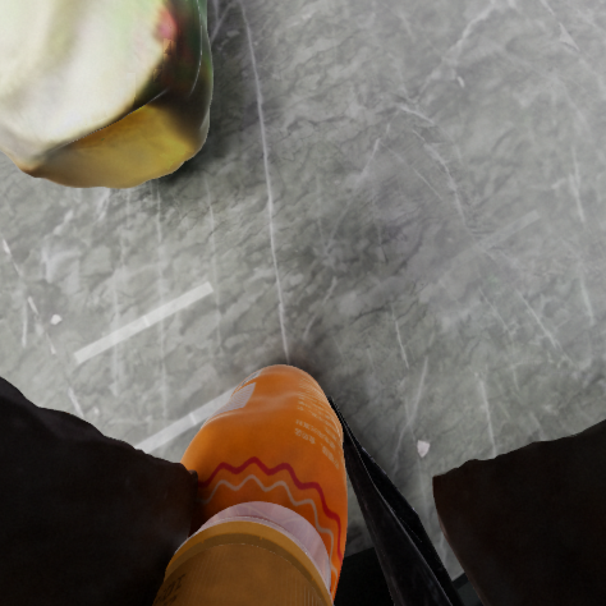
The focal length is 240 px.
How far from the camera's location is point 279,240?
0.511 feet

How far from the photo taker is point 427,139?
0.163 metres

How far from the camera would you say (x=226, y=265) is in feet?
0.501

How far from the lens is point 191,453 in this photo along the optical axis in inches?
3.50

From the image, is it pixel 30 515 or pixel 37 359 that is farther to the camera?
pixel 37 359

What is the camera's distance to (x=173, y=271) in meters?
0.149

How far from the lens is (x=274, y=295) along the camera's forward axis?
159 millimetres

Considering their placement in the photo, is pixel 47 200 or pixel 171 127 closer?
pixel 171 127

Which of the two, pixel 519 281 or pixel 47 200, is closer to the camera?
pixel 47 200

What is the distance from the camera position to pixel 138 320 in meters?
0.149

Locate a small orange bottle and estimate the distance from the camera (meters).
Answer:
(252, 485), 0.075 meters

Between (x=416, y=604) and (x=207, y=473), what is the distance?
8.3 cm

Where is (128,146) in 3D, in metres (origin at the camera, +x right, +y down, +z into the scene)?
(-0.074, -0.067, 0.083)

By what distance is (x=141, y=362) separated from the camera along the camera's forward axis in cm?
15.2

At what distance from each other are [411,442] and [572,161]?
23.9 centimetres

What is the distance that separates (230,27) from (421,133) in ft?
0.535

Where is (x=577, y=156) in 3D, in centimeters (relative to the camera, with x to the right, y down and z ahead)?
(20.8, -11.7, 17.9)

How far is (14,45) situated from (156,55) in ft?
0.121
